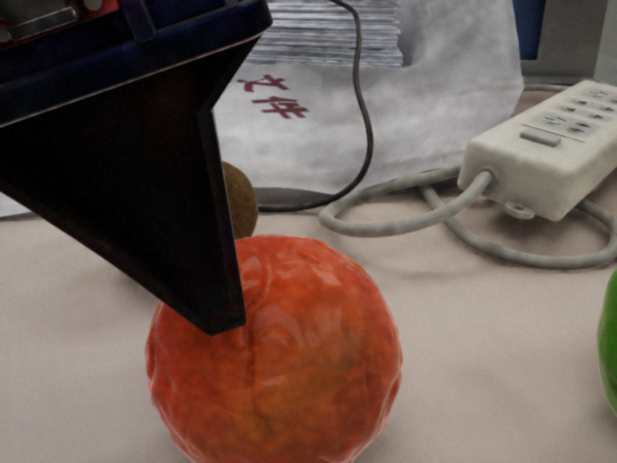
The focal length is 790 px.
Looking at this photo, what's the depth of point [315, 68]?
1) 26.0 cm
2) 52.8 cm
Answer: 2
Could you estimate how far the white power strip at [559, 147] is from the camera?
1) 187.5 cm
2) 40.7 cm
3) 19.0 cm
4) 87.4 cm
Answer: 2
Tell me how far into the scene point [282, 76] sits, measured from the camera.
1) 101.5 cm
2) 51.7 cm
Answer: 2
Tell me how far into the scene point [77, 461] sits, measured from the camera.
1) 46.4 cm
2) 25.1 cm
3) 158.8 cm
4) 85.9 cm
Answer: 2
